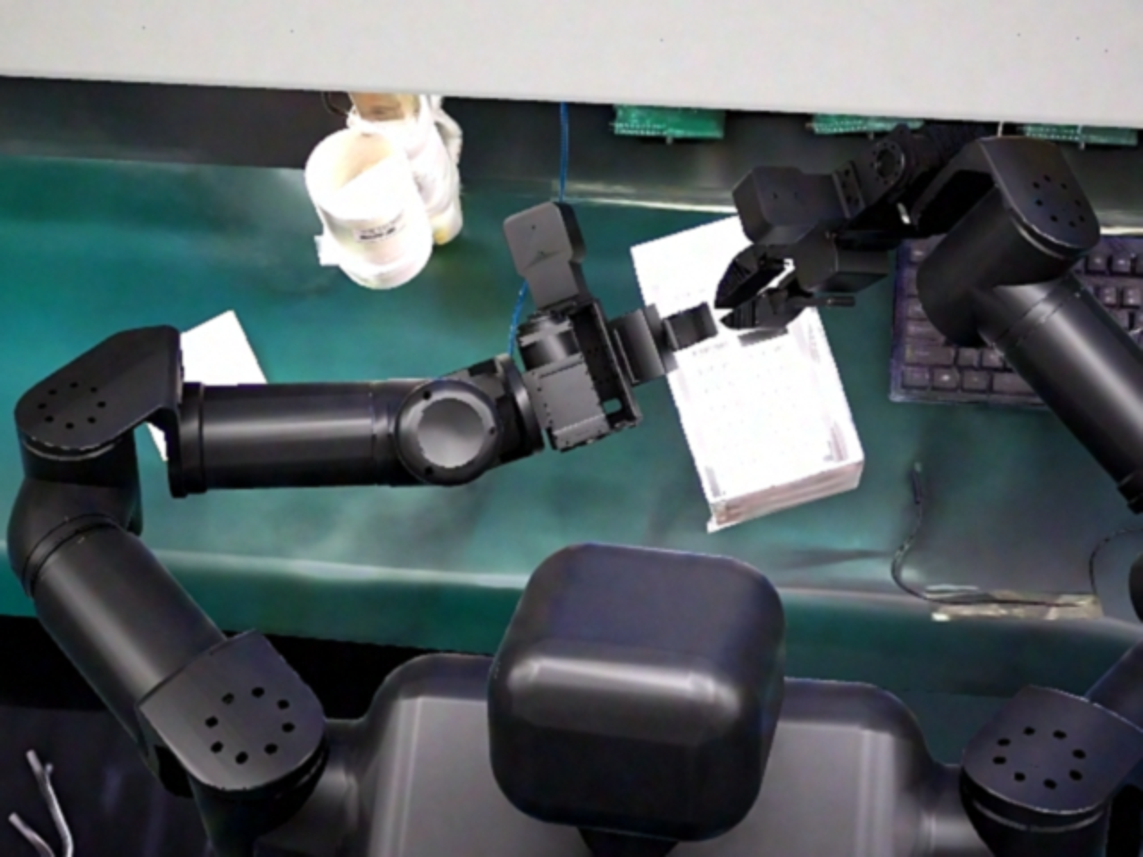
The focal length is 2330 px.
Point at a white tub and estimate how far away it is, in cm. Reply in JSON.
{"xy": [338, 181], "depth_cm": 180.1}
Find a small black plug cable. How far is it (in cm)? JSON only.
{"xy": [915, 482], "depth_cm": 186.8}
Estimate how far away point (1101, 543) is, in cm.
184.5
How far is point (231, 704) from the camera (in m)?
1.375
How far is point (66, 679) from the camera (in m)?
2.183
